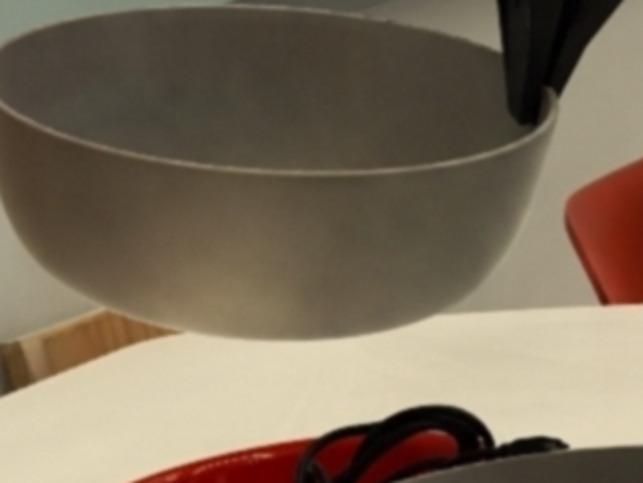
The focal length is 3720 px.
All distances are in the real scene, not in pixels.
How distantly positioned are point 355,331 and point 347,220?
0.147 ft

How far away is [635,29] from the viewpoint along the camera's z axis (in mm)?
2551

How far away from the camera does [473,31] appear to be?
2385 mm

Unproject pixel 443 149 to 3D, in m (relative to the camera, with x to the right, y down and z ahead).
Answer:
(0.038, -0.029, 1.151)

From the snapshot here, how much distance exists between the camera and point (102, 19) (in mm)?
1150

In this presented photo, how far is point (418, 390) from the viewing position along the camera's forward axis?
1.745 m

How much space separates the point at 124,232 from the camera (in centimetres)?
102.9

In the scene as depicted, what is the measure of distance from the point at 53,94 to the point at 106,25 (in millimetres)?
30

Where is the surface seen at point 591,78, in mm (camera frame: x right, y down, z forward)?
(181, -109, 2501)

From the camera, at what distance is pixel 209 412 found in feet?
5.814

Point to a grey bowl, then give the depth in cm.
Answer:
(386, 220), 102.4 cm

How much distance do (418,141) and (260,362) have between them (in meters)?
0.725

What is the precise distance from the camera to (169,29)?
3.815 ft

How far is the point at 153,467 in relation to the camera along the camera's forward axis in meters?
1.675

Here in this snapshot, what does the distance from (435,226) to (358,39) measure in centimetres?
14.5
